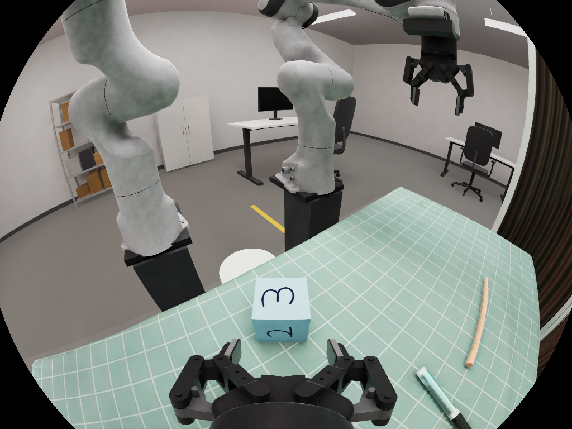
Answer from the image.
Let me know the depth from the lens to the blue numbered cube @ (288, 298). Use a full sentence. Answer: From the lens, the blue numbered cube @ (288, 298) is about 24.2 cm away.
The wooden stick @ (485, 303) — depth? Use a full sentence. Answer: The camera sees the wooden stick @ (485, 303) at a depth of 23.9 cm.
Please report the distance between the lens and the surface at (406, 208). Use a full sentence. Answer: Relative to the camera, the surface at (406, 208) sits at a depth of 57.4 cm.
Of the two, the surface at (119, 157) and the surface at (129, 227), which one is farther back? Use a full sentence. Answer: Between the surface at (119, 157) and the surface at (129, 227), the one lying at greater depth is the surface at (129, 227).
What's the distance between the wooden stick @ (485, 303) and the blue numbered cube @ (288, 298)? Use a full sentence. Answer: As the crow flies, the wooden stick @ (485, 303) to the blue numbered cube @ (288, 298) is 38.4 cm.
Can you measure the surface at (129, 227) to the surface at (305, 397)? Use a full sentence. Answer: As the crow flies, the surface at (129, 227) to the surface at (305, 397) is 43.8 cm.
